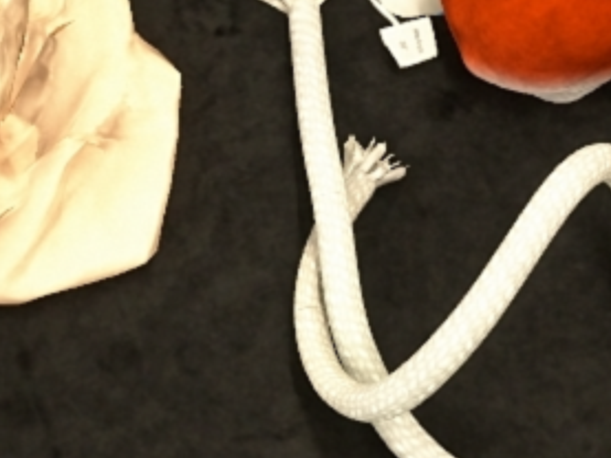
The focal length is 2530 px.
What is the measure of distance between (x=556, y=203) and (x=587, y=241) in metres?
0.106

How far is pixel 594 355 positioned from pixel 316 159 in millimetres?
121

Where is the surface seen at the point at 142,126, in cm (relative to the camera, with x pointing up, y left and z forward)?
(3.8, 6.0, 93.5)

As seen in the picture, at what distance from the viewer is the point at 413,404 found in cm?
84.0

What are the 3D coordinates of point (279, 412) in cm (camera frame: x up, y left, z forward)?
(-6.6, 0.9, 90.7)

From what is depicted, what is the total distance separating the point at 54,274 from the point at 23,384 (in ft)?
0.137

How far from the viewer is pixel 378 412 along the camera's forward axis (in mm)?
850

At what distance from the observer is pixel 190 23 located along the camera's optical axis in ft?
3.149

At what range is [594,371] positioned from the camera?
911mm

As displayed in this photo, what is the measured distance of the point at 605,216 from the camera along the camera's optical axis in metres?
0.933

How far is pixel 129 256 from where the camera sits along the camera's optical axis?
36.19 inches

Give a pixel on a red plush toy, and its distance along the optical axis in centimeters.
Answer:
[548,18], 90.0 centimeters

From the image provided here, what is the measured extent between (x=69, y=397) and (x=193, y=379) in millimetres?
45

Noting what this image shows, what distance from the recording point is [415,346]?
0.916 meters

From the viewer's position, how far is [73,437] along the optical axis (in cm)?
90.4
